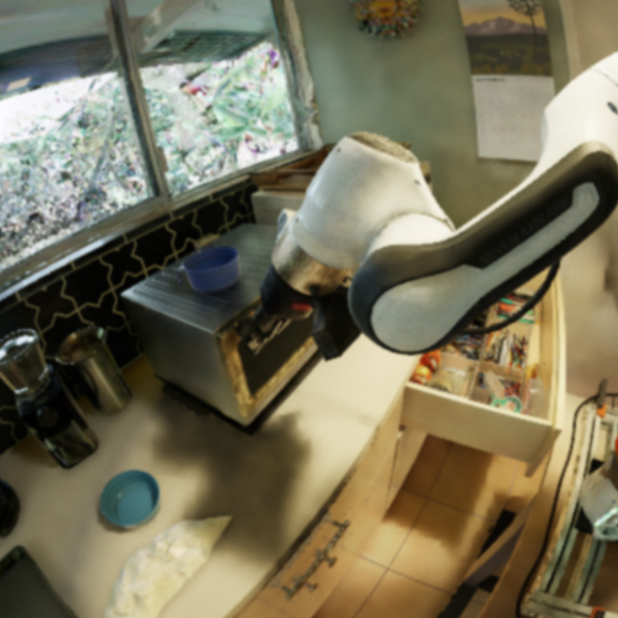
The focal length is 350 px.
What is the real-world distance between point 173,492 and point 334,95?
146.6 centimetres

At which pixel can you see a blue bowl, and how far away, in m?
(218, 270), 0.581 m

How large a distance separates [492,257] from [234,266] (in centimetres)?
46.8

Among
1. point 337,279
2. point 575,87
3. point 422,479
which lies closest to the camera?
point 575,87

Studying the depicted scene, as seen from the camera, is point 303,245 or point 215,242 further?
point 215,242

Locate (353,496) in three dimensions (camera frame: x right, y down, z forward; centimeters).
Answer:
(10.3, 39.5, 65.8)

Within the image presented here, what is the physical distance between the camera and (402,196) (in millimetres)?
305

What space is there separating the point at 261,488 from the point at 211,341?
0.272 meters

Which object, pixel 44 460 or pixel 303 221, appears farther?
pixel 44 460

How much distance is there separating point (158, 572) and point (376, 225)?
55.8 centimetres

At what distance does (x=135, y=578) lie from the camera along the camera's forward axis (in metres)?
0.370

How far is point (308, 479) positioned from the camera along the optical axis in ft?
1.812

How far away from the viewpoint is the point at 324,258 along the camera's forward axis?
0.346m

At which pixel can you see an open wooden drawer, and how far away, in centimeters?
(509, 440), 69.5 centimeters

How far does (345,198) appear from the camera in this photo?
301 mm

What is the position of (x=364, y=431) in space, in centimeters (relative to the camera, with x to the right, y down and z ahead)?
(10.9, 23.1, 62.5)

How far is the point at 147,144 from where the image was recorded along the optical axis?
802 mm

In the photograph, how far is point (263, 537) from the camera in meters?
0.464

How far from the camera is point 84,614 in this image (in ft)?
1.024

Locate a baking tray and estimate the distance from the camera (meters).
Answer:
(10, 578), 0.320 meters
